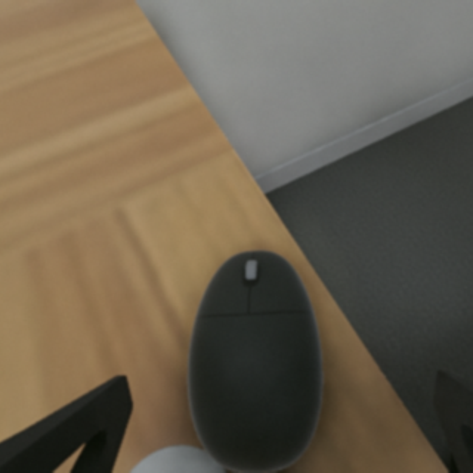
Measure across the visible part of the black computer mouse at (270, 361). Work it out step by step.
Actual size ~ 6.7 cm
Edges: (188, 361), (321, 361)
Size in the image = 321 - 188 = 133 px
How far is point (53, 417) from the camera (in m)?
0.072
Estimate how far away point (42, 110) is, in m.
0.302
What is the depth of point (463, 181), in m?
1.134
